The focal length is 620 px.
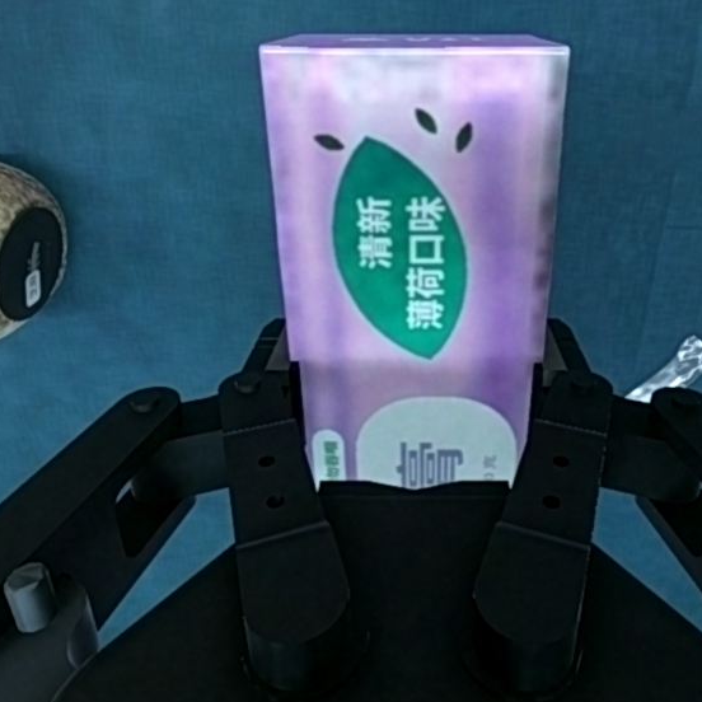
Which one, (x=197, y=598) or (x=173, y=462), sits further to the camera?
(x=173, y=462)

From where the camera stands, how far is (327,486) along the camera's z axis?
0.345ft

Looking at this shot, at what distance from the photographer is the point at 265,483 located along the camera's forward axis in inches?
3.80

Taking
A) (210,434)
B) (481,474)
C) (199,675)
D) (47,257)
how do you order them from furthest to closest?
(47,257)
(481,474)
(210,434)
(199,675)

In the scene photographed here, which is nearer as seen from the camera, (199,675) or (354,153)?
(199,675)

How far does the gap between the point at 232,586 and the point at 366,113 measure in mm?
78

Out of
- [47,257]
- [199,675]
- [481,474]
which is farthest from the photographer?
[47,257]

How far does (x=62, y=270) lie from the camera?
371mm

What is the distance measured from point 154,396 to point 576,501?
0.259 ft

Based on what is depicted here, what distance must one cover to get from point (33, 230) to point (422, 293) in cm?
27.4

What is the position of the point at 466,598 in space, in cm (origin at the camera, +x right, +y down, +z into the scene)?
(1.5, 3.1, 8.4)

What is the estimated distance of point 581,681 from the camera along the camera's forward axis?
0.07 m

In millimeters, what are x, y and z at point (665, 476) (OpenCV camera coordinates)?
(60, 24, 116)

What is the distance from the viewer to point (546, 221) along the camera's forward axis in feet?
0.38

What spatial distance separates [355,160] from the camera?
0.11m

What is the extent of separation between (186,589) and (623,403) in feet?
0.28

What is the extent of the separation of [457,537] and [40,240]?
0.31 m

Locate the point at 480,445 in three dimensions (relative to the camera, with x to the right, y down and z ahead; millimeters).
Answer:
(30, 21, 144)

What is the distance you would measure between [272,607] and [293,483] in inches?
0.88

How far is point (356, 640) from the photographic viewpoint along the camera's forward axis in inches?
3.14

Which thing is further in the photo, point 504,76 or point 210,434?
point 210,434

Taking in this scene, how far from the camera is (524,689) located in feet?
0.24

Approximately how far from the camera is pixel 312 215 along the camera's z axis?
0.391 feet
